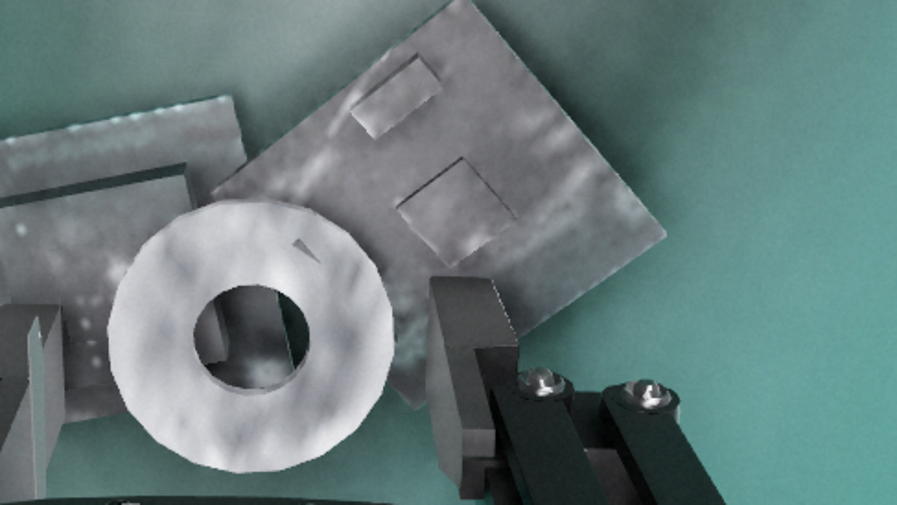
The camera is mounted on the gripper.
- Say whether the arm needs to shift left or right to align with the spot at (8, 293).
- left
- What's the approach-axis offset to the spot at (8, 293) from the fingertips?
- 0.8 centimetres
